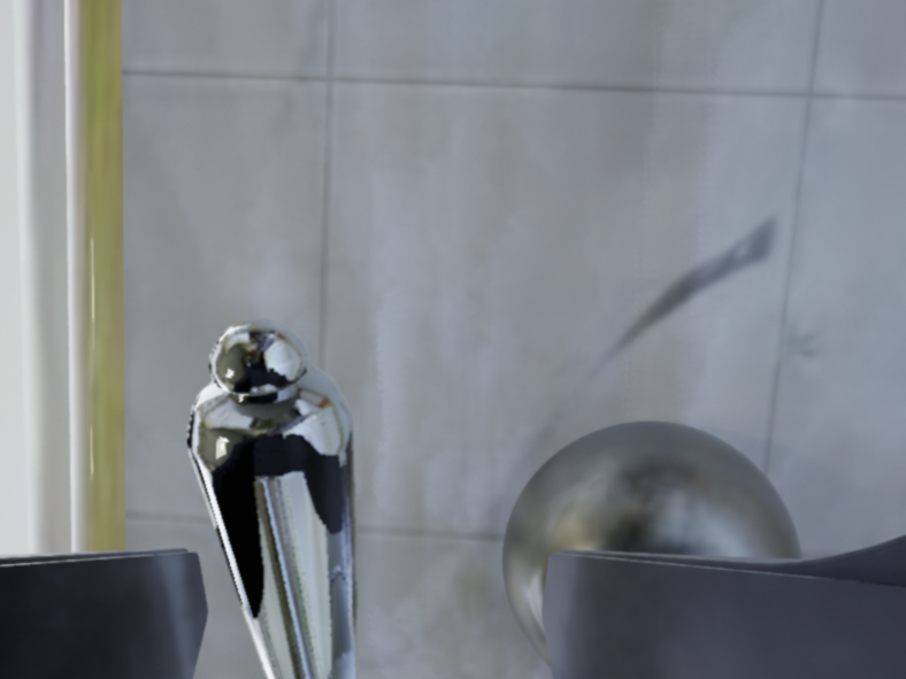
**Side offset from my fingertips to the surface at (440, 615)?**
Right 14 millimetres

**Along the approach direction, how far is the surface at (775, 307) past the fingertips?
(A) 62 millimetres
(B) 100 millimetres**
B

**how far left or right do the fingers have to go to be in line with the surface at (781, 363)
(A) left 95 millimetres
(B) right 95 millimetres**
B

